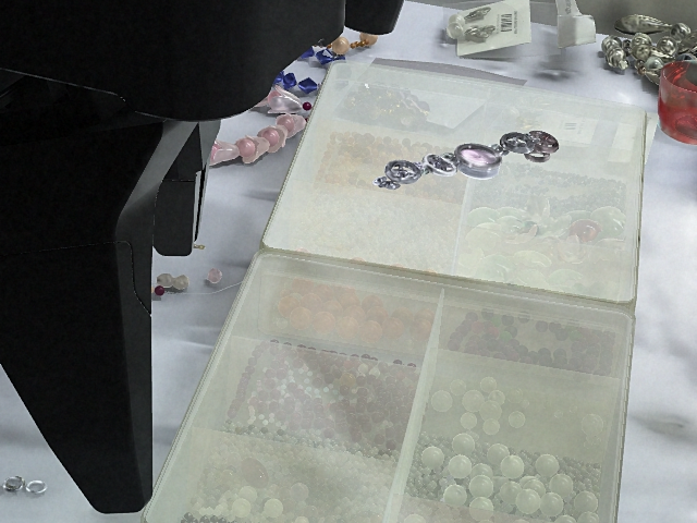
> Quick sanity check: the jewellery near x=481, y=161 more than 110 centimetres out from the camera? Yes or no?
no
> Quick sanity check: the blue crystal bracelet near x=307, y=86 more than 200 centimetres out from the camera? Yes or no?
no
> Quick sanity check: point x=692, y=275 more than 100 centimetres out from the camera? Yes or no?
no
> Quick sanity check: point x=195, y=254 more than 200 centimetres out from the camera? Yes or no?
no
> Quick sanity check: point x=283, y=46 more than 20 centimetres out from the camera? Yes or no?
yes
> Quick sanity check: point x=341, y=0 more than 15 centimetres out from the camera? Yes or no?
yes
